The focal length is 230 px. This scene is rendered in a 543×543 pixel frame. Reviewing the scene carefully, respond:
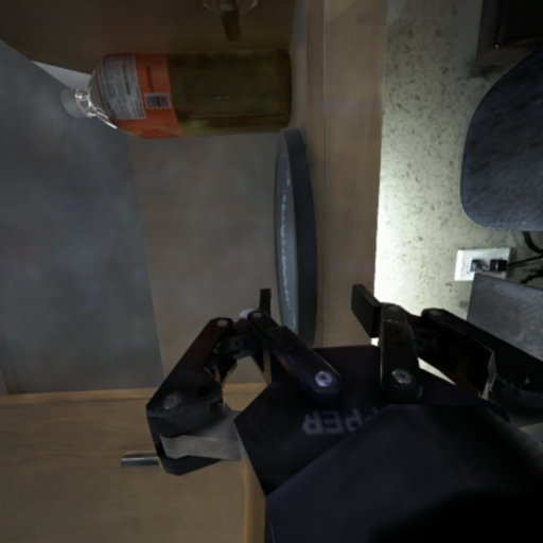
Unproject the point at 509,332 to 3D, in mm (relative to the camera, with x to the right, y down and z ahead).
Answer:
(412, 106, 390)

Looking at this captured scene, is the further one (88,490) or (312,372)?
(88,490)

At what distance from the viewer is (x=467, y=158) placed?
0.434 m

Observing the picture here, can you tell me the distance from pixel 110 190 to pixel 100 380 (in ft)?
1.105

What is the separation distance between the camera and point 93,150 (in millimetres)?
385

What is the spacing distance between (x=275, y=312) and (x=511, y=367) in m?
0.495

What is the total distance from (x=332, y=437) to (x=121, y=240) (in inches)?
19.99

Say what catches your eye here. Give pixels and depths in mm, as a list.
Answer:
- dark round dish [302,302]: 182 mm
- bottle [244,98]: 275 mm

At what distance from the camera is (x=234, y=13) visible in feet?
0.683

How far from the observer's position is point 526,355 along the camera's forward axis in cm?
8.5

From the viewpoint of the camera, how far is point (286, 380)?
0.083 meters

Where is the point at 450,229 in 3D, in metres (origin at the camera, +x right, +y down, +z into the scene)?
(0.395, -0.093, 0.498)

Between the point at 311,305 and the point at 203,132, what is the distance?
28.8 centimetres

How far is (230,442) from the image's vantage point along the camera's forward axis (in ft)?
0.227

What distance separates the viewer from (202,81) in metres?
0.269

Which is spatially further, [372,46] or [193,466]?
[372,46]

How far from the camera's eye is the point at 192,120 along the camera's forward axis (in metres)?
0.287

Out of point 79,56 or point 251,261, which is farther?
point 251,261
